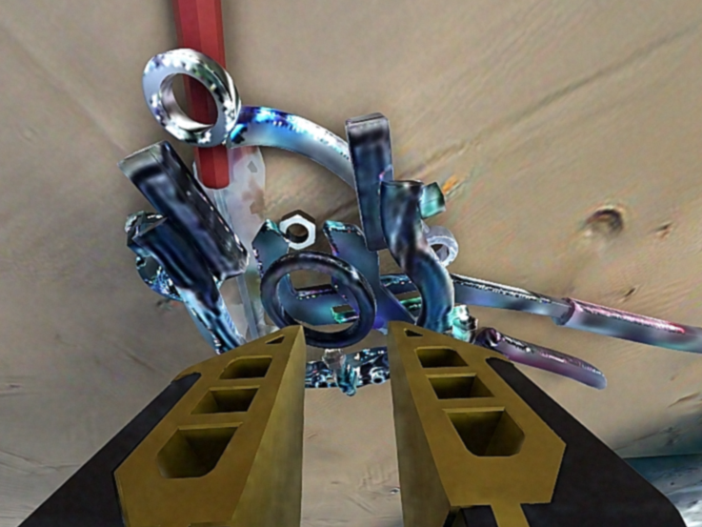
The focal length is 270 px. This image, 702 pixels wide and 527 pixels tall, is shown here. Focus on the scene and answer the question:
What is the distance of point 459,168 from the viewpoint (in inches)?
4.26

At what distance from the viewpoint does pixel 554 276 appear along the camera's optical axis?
0.470 ft

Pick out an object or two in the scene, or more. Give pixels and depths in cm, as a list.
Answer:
- black ring [278, 314]: 11.4 cm
- pliers [644, 332]: 13.1 cm
- hex nut [298, 217]: 10.7 cm

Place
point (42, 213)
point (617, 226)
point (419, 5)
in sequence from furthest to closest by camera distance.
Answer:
point (617, 226)
point (42, 213)
point (419, 5)

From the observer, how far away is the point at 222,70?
0.07 m

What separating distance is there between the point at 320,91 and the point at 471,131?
5.6 centimetres

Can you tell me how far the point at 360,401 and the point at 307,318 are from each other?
0.10m

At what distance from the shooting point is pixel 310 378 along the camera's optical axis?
14.2cm

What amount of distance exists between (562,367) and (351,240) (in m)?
0.16

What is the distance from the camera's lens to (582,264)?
14.0 cm

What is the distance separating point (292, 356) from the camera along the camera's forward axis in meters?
0.07

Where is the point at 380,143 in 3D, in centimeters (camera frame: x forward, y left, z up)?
(7.9, -0.8, 3.4)

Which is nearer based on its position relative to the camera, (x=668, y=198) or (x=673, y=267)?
(x=668, y=198)

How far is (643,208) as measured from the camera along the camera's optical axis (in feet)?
0.41

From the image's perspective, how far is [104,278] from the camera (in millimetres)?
123

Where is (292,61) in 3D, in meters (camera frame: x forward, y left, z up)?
(0.086, 0.018, 0.063)

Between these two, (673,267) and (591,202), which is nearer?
(591,202)

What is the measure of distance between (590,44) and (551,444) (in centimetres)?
11.9
